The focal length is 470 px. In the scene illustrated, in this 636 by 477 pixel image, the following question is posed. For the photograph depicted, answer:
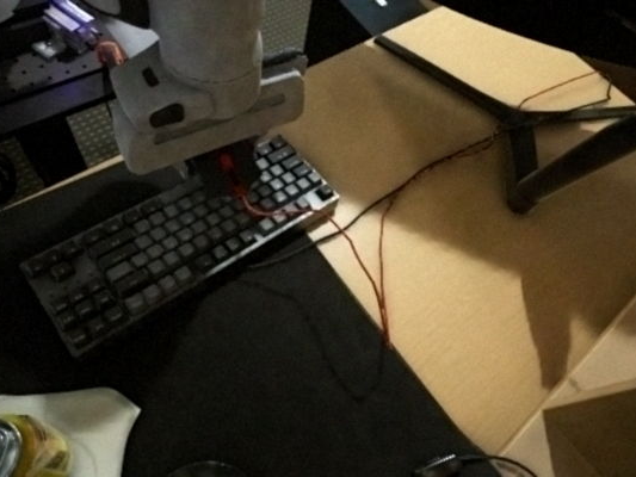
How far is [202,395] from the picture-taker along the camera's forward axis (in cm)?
51.1

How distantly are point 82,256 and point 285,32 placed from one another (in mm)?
1621

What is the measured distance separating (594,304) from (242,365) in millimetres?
485

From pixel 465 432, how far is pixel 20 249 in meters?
0.553

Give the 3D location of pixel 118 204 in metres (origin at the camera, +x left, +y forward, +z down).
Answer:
(0.249, 0.599, -0.043)

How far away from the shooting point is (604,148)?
51.2 centimetres

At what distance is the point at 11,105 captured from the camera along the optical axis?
675 millimetres

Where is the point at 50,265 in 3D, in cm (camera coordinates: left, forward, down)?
(29.2, 52.5, 2.9)

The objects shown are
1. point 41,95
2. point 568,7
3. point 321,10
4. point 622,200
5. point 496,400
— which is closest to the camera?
point 496,400

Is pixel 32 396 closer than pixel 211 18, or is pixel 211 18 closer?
pixel 211 18

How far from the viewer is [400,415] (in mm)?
534

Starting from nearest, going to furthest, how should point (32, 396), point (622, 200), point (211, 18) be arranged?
point (211, 18) → point (32, 396) → point (622, 200)

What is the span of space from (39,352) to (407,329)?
0.412m

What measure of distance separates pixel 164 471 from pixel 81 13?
2.088ft

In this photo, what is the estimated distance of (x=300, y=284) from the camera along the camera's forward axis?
1.929ft

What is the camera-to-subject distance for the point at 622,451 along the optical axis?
1.558ft

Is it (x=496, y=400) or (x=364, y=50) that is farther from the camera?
(x=364, y=50)

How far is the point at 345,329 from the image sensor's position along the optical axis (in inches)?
22.46

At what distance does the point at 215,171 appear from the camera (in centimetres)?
52.8

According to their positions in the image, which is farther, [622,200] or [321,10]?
[321,10]

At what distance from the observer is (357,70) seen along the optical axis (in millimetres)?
783

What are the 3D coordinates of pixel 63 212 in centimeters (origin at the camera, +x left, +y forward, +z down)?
(30.8, 58.3, -3.1)

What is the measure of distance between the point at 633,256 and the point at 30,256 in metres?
0.815
